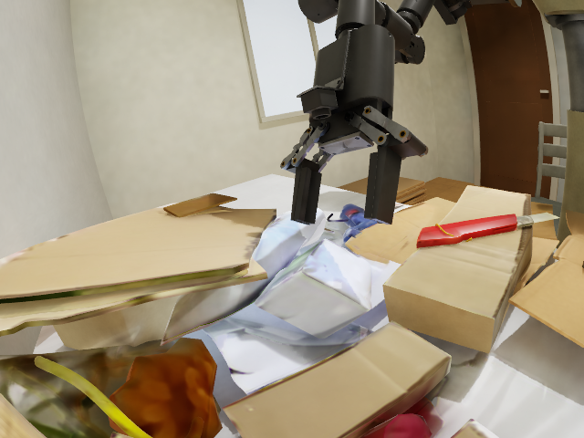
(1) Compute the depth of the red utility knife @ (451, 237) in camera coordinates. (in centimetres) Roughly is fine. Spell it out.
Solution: Twenty-five centimetres.
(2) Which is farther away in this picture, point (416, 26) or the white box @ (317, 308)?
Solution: Point (416, 26).
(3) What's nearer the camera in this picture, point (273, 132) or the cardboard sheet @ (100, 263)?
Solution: The cardboard sheet @ (100, 263).
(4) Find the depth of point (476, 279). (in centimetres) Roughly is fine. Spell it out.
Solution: Twenty centimetres.
